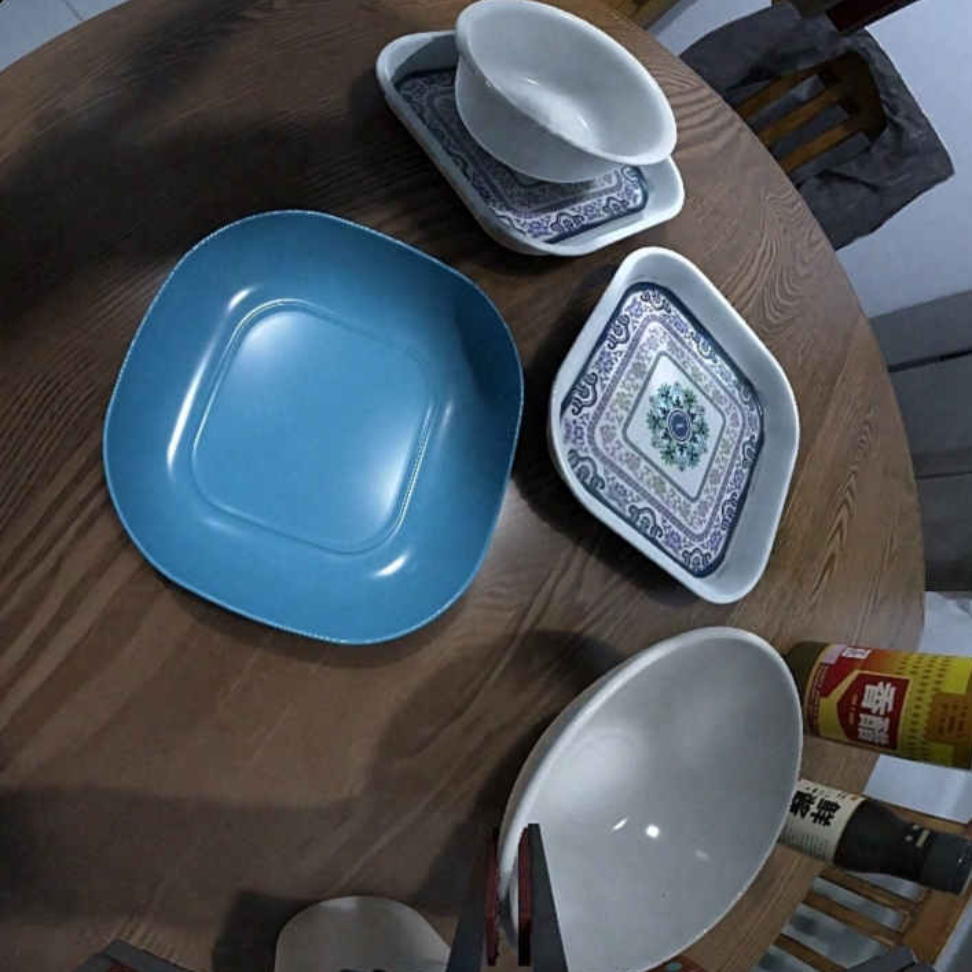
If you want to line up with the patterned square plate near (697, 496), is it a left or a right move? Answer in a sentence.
With respect to the fingers, the patterned square plate near (697, 496) is located on the right.

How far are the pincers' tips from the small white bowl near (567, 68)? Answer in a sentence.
The small white bowl near (567, 68) lies roughly 35.6 cm from the fingertips.

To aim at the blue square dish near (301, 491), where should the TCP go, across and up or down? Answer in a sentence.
The alignment correction needed for the blue square dish in the gripper's own frame is 7.0 cm to the left and 11.6 cm up.

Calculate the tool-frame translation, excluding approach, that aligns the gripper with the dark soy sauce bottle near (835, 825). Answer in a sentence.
The in-plane displacement between the gripper axis and the dark soy sauce bottle near (835, 825) amounts to 17.4 cm to the right and 5.9 cm down.

